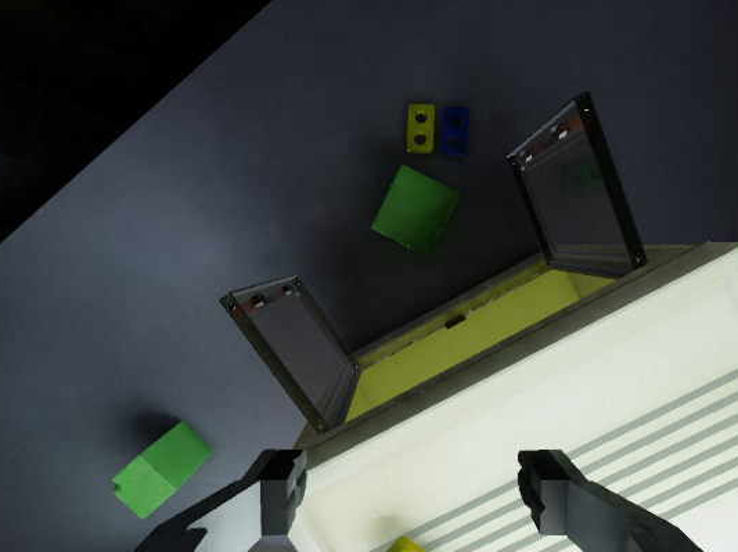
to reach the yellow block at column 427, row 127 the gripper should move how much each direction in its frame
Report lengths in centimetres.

right 2.1 cm, up 21.1 cm, forward 18.1 cm

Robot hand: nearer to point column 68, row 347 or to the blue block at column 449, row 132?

the blue block at column 449, row 132

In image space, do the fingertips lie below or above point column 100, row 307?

below

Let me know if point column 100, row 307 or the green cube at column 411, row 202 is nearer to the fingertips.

the green cube at column 411, row 202

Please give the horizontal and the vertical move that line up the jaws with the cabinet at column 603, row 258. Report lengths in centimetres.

right 13.5 cm, up 8.0 cm

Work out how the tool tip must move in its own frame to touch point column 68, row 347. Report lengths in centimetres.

left 37.4 cm, down 1.7 cm, forward 20.6 cm

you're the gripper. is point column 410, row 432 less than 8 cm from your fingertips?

yes

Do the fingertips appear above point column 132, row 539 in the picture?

yes

